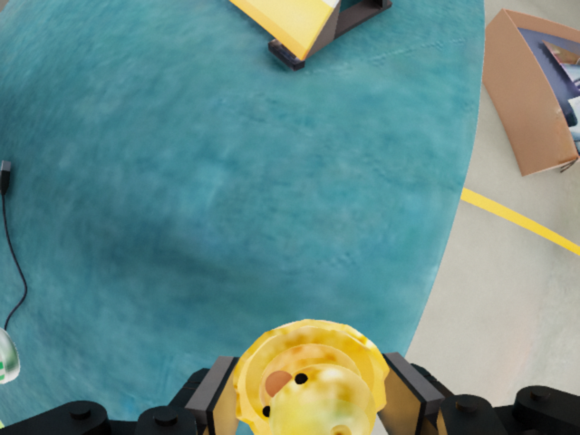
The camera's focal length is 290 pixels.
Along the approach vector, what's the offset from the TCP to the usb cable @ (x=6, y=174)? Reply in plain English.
Counting only the direction the gripper points, the usb cable @ (x=6, y=174) is ahead of the jaw tips by 9.4 cm.
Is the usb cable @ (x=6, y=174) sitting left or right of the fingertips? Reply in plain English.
To center on the usb cable @ (x=6, y=174), the arm must translate left.
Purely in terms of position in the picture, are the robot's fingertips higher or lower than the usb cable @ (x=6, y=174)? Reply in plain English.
In the picture, the robot's fingertips appear lower than the usb cable @ (x=6, y=174).
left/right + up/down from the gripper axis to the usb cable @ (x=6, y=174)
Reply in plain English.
Aligning the claw with the usb cable @ (x=6, y=174) in the tool frame takes 28.9 cm to the left and 10.7 cm up.
